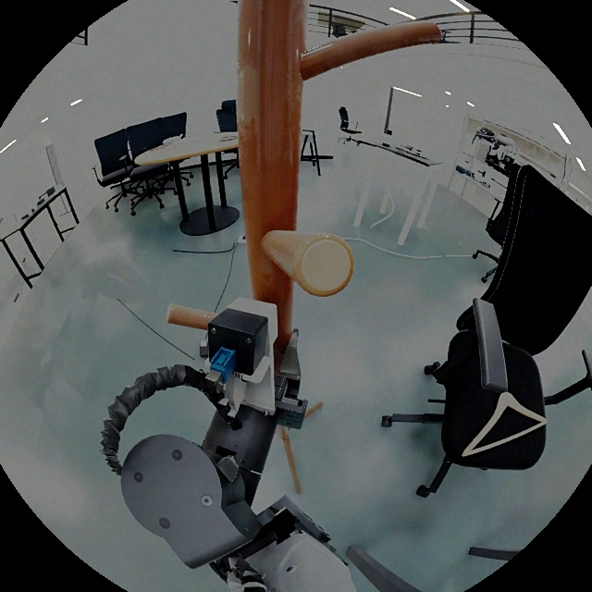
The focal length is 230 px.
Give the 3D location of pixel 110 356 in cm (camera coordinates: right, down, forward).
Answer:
(-105.5, 34.5, 101.1)

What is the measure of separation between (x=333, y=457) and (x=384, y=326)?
762 millimetres

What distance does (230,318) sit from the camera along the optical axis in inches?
5.18

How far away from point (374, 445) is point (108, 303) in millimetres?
1794

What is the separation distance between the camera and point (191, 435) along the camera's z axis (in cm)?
81.0

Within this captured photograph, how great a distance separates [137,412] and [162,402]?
148 mm

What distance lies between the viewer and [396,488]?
0.670 metres

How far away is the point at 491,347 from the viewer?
37.4 cm

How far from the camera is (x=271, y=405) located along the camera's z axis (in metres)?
0.163

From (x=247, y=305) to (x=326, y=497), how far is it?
3.083ft

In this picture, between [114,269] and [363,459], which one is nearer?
[363,459]

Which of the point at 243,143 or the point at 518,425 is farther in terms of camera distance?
the point at 518,425

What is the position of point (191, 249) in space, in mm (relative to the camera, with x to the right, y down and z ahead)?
(-826, -368, 1695)

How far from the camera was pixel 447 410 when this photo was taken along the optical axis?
1.744ft

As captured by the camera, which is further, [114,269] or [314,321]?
[114,269]

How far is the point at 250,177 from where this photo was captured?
0.114 meters

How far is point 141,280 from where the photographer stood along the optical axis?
1.437 metres
